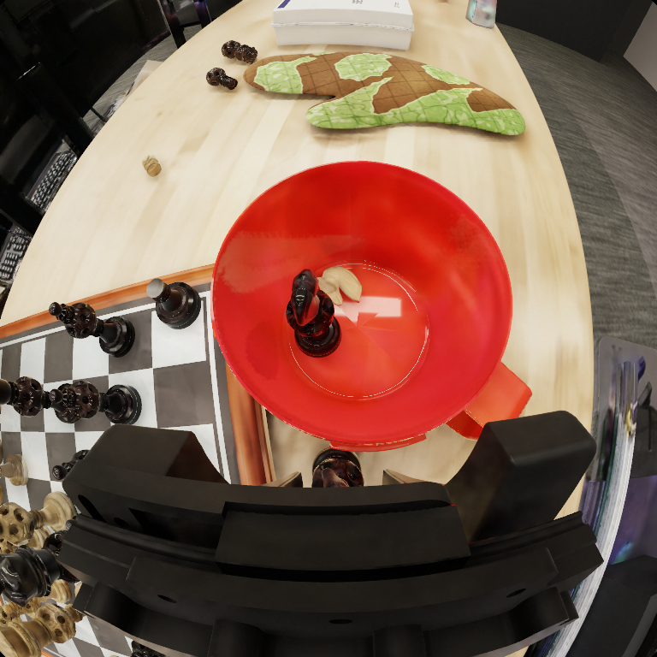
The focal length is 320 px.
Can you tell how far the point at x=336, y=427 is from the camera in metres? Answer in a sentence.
As far as I can tell, the point at x=336, y=427 is 0.144 meters from the camera.
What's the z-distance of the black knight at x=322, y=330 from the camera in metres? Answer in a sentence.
As far as I can tell, the black knight at x=322, y=330 is 0.162 meters from the camera.
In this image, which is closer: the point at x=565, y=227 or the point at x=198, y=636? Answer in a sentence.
Looking at the point at x=565, y=227 and the point at x=198, y=636, what sits nearer the lens is the point at x=198, y=636.
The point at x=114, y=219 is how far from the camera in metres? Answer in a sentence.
Along the camera's viewing axis, the point at x=114, y=219 is 0.249 meters out.
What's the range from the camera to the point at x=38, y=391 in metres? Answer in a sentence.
The camera is separated from the point at x=38, y=391 by 0.137 meters.
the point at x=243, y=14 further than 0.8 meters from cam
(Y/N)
N
